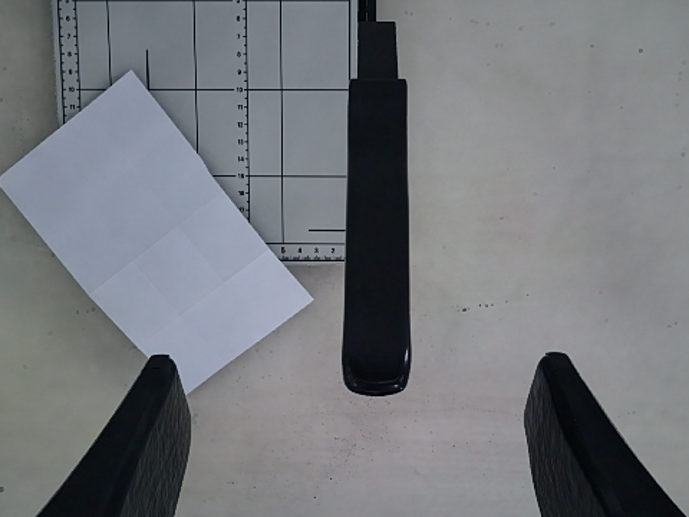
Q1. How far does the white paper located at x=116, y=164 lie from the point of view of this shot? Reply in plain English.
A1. The white paper located at x=116, y=164 lies at roughly 387 millimeters from the camera.

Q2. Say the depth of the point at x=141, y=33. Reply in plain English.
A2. From where the picture was taken, the point at x=141, y=33 is about 379 millimeters away.

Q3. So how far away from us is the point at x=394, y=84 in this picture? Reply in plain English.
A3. The point at x=394, y=84 lies at roughly 208 millimeters from the camera.

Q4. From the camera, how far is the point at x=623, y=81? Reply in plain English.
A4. The point at x=623, y=81 is at a depth of 405 millimeters.

